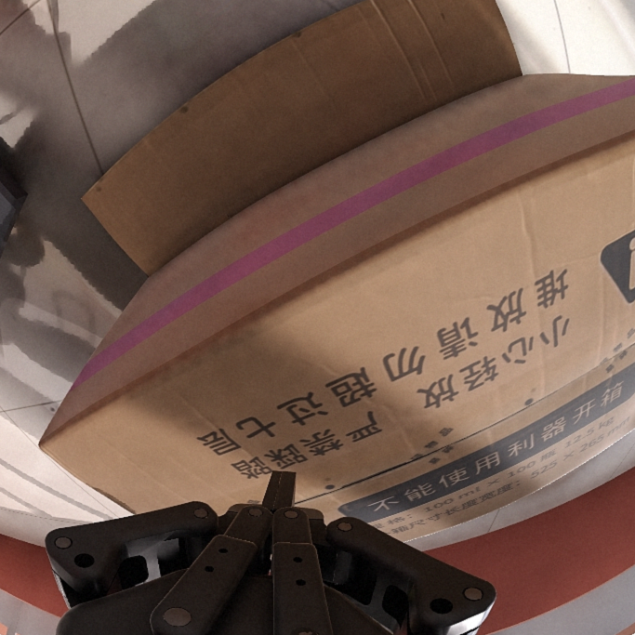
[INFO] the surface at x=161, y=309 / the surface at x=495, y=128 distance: 10.0 in
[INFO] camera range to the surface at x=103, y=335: 17.9 in
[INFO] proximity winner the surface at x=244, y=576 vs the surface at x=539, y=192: the surface at x=244, y=576
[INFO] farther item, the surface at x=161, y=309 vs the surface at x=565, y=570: the surface at x=565, y=570
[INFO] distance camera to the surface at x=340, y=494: 8.3 in
